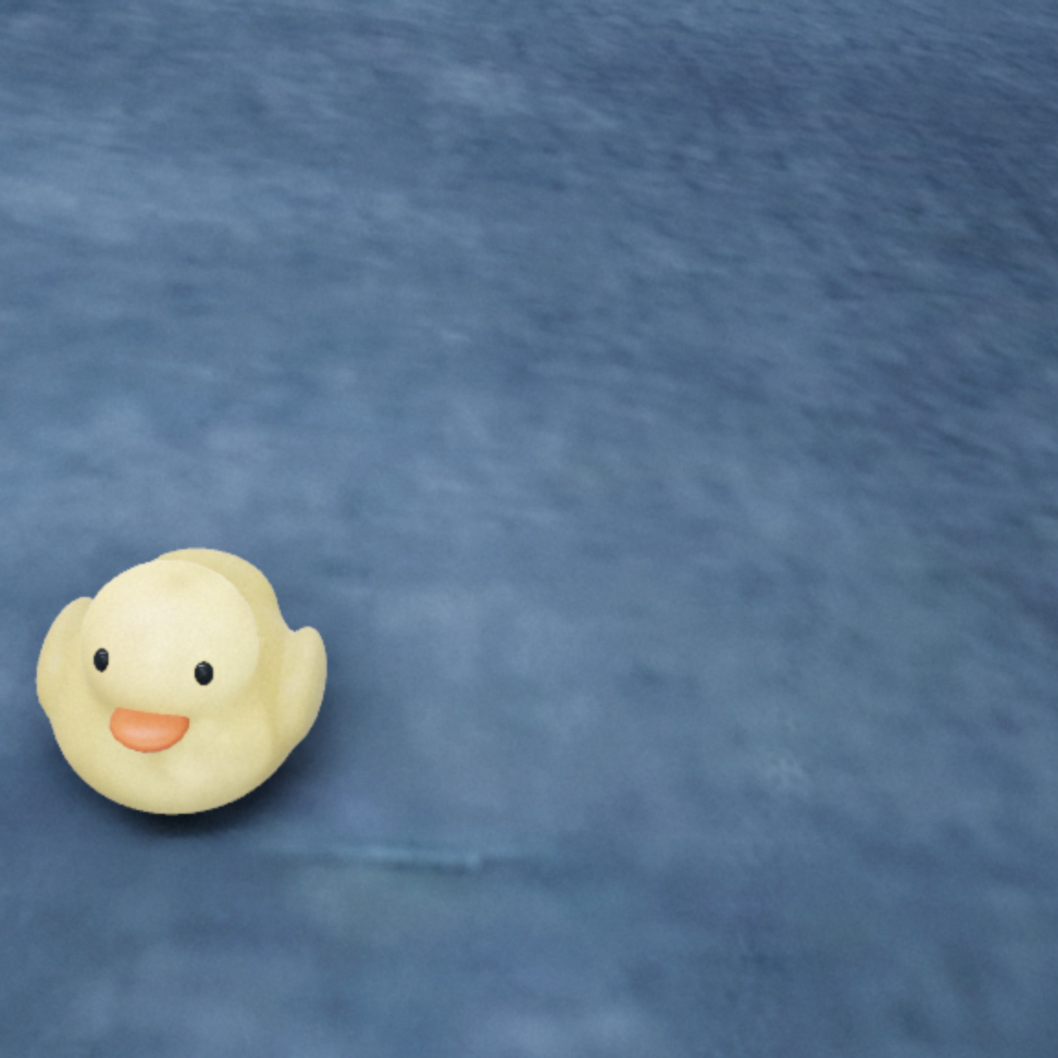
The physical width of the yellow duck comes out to 3.5 centimetres.
